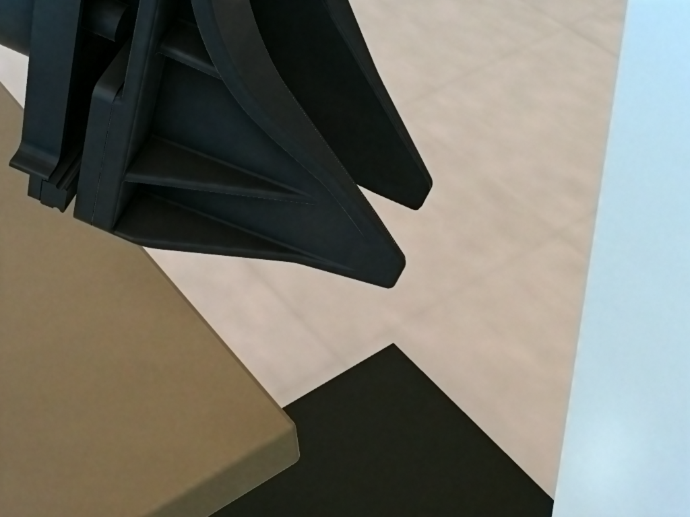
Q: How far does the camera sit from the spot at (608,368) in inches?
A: About 8.8 in.
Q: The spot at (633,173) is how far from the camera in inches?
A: About 7.5 in from the camera.
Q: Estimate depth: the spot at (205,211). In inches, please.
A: It's roughly 11.5 in from the lens.
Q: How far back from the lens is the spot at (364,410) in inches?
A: Looks like 42.7 in.
